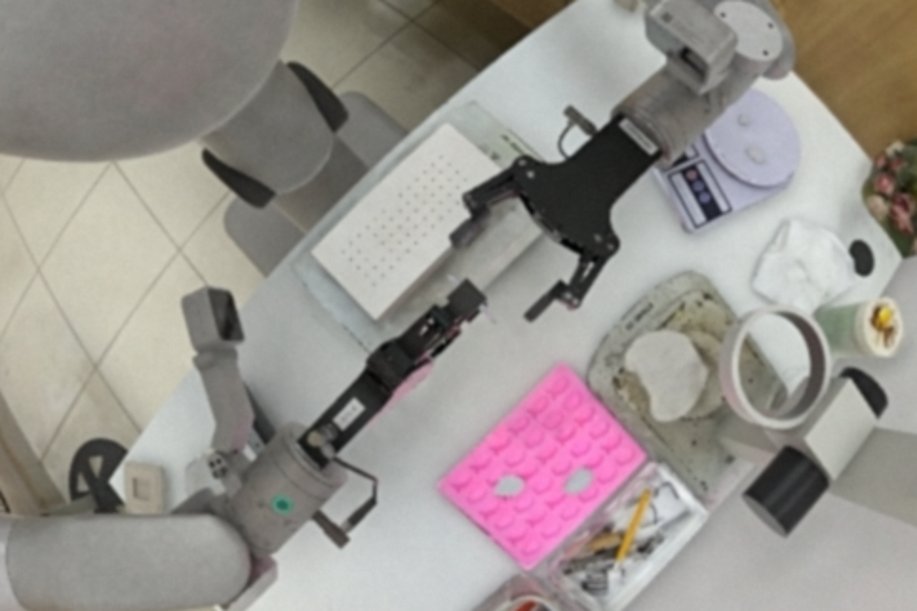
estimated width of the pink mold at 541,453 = 20 centimeters.
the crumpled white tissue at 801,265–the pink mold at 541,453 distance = 41 centimeters.
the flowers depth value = 44 centimeters.
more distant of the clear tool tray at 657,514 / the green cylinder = The clear tool tray.
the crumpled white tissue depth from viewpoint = 54 centimeters.
